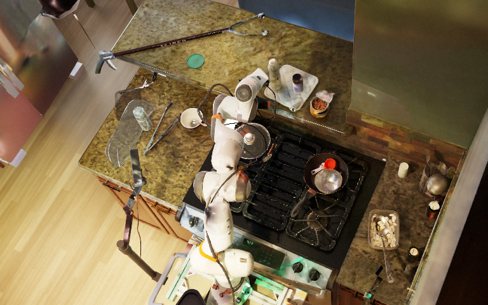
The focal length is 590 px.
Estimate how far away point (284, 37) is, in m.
2.931
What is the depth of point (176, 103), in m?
3.050
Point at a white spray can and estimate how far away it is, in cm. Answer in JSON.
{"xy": [273, 81], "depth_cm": 272.6}
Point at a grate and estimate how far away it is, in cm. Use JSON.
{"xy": [302, 187], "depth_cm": 269.9}
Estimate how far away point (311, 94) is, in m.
2.761
